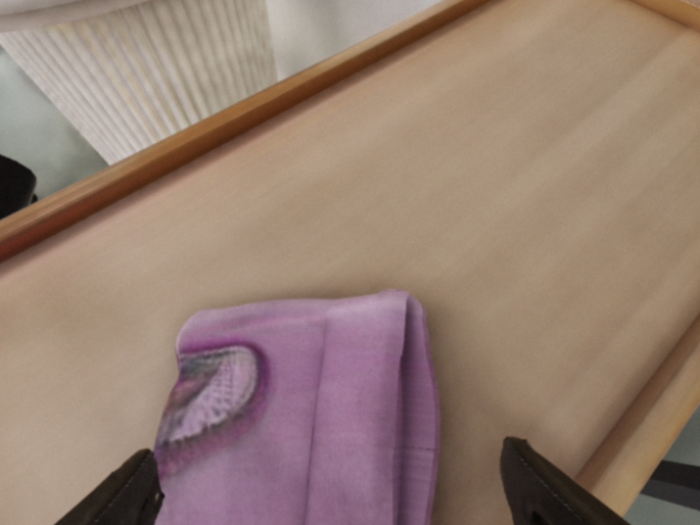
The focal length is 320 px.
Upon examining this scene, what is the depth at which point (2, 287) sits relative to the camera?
0.545 feet

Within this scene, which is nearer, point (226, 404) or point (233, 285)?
point (226, 404)

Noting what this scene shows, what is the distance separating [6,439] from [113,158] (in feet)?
1.111

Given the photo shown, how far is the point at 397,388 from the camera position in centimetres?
12.9

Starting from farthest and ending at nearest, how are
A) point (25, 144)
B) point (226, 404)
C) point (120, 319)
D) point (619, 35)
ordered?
point (25, 144) → point (619, 35) → point (120, 319) → point (226, 404)

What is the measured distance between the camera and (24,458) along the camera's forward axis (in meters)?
0.145

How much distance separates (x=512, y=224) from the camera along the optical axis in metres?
0.210

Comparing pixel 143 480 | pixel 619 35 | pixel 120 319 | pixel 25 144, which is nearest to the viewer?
pixel 143 480

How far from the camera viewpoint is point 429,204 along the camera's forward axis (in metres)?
0.210

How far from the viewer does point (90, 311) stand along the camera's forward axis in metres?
0.168

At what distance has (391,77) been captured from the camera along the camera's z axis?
250 mm

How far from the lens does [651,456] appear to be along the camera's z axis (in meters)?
0.158

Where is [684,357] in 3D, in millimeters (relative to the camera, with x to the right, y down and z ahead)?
(161, 43, 177)

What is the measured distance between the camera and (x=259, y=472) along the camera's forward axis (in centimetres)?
12.9

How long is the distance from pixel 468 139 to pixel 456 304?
0.125 meters

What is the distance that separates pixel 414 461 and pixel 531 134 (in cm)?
22.9

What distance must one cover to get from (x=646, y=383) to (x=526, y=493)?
0.148 m

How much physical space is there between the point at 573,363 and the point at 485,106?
7.33 inches

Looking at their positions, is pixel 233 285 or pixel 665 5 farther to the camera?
pixel 665 5

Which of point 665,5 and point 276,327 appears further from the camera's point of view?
point 665,5

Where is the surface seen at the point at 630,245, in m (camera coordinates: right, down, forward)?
(0.169, -0.014, 0.211)

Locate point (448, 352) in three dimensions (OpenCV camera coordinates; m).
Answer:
(0.050, 0.045, 0.180)

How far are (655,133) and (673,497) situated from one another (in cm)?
71.3
